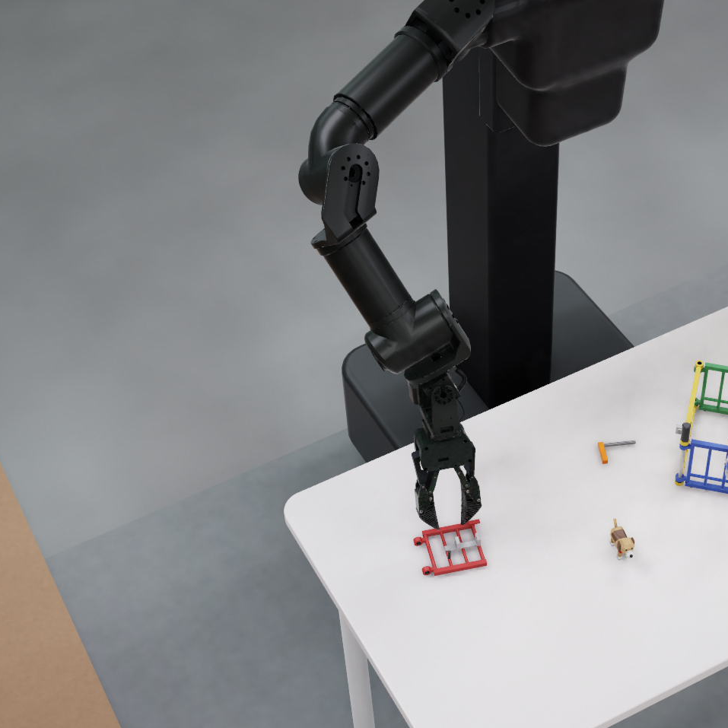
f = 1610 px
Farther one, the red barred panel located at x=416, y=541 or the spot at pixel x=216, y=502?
The spot at pixel x=216, y=502.

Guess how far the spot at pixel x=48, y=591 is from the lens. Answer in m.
Roughly 3.47 m.

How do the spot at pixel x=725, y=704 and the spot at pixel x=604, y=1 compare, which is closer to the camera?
The spot at pixel x=604, y=1.

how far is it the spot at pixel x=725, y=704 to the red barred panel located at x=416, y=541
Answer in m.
Roughly 1.01 m.

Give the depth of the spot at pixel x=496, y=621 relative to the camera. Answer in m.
Roughly 2.42 m.

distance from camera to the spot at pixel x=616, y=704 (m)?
Roughly 2.31 m.

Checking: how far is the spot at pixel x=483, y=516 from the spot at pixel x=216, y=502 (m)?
Roughly 1.18 m.

